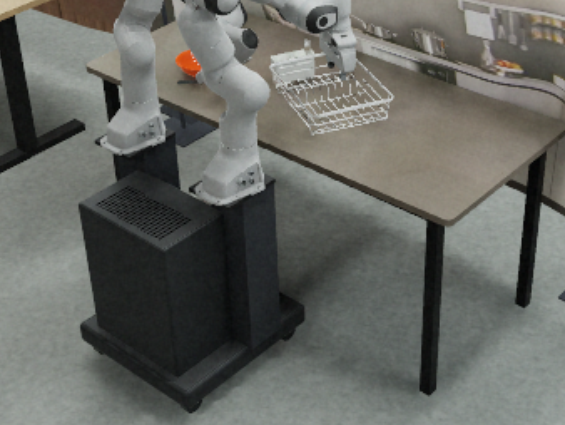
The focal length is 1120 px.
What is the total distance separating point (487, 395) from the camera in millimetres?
3694

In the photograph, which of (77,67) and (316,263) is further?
(77,67)

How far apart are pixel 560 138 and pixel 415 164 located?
512 millimetres

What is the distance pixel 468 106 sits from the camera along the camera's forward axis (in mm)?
3773

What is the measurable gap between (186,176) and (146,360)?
1.330m

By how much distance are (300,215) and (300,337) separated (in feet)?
2.461

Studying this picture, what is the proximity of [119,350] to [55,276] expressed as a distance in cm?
68.1

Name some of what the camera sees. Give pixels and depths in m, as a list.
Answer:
- white cutlery holder (311, 72): 3.953 m

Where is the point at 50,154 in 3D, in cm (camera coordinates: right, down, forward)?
(-104.0, -25.9, 503.5)

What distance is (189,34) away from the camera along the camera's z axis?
119.59 inches

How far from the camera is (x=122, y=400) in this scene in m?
3.731

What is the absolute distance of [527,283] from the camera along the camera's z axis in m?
3.984

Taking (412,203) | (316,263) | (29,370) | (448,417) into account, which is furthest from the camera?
(316,263)

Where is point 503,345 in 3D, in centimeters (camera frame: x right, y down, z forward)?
(76.2, 45.7, 389.0)

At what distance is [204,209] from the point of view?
3.480 metres

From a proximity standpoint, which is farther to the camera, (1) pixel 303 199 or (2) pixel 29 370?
(1) pixel 303 199

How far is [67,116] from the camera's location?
5.319 meters

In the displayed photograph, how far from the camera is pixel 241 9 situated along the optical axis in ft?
12.290
